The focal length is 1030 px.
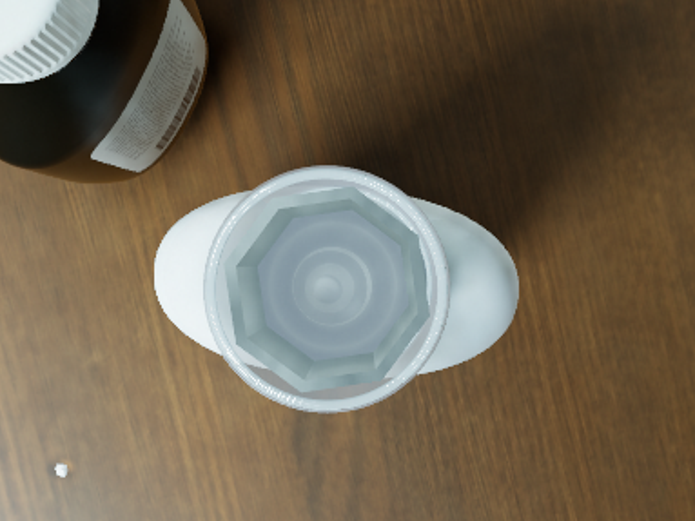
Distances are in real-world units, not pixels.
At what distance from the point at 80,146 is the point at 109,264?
0.224 feet

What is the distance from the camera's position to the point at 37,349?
0.27m

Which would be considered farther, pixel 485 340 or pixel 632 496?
pixel 632 496

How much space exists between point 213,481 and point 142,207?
0.07 meters

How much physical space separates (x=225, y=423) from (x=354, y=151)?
78mm

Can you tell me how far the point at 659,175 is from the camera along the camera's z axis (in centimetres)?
26.3

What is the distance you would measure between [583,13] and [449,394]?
0.340ft

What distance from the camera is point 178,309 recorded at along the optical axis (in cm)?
16.9

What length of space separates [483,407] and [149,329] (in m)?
0.09

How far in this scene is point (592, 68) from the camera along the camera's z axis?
26.4 cm

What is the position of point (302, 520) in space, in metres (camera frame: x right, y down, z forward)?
(-0.012, 0.067, 0.264)

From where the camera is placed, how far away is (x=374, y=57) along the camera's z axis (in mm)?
265

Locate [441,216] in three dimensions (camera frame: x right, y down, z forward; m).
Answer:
(0.015, -0.007, 0.167)

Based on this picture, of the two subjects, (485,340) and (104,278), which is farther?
(104,278)

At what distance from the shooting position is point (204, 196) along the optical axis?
265mm

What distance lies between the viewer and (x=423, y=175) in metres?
0.26

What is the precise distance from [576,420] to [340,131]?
96mm

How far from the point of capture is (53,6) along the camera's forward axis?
6.08 inches

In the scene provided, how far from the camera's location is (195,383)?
0.27 metres

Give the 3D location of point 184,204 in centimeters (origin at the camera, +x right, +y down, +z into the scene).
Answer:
(-4.2, -1.4, 26.5)
